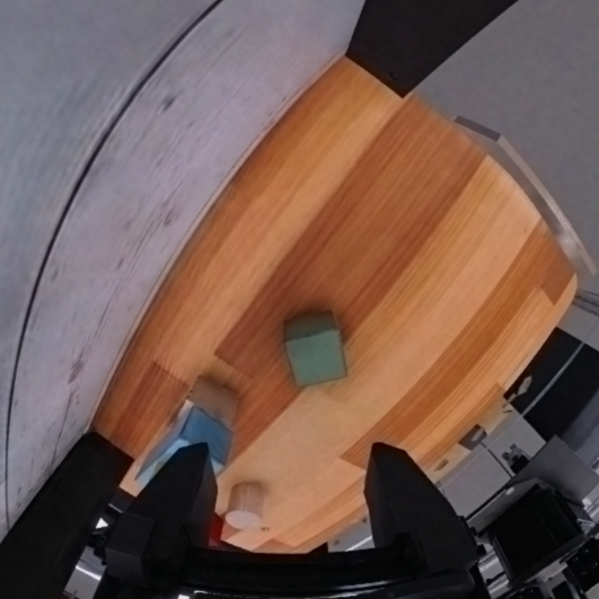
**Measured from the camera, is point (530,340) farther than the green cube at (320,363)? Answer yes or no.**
yes

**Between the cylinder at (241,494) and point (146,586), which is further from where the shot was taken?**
cylinder at (241,494)

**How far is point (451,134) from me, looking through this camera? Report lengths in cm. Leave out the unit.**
15.4

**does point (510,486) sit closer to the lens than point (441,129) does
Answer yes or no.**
no

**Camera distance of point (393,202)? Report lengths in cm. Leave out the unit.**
16.6

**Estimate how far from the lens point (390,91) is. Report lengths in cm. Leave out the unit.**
14.7

